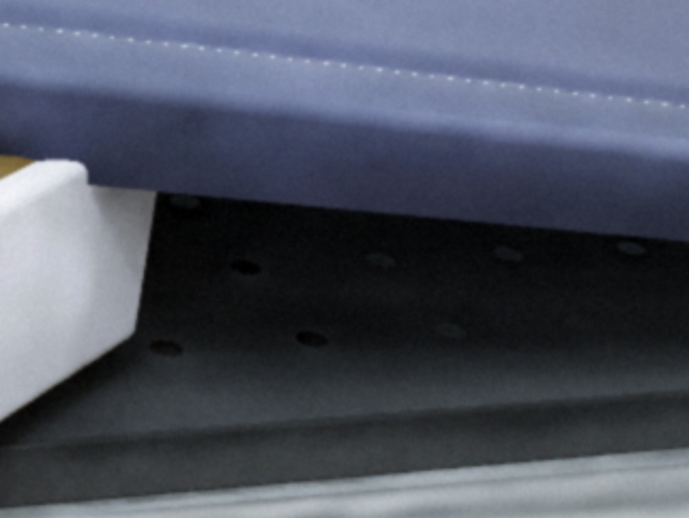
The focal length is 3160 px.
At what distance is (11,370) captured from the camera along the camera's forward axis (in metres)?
0.445

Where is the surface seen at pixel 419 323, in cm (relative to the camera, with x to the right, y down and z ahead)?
(1.2, 1.1, 51.6)

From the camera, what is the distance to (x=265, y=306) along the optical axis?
0.512 metres

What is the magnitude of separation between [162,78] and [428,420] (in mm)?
77

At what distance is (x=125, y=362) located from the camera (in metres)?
0.485

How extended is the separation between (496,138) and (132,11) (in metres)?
0.058

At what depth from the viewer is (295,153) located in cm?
45.7

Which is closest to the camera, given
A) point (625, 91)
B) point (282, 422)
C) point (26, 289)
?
point (26, 289)

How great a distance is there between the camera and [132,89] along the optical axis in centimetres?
44.1

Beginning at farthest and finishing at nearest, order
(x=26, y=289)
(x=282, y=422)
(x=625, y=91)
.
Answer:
(x=625, y=91) > (x=282, y=422) > (x=26, y=289)

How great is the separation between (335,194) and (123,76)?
4.1 centimetres

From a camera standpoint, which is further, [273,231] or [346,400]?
[273,231]

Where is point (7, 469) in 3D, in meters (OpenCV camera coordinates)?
(-0.049, 0.030, 0.457)

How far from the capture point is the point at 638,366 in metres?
0.516

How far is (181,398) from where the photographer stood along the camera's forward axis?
47.8cm

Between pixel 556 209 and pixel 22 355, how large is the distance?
0.089 m

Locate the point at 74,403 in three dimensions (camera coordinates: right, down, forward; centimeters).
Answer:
(-4.0, 2.1, 47.0)

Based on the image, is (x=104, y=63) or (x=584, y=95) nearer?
(x=104, y=63)

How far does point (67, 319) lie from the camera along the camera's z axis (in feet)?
1.495

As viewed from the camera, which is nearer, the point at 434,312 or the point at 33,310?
the point at 33,310

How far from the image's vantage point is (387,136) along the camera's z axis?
0.462m

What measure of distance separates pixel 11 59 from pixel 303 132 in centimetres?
4.6
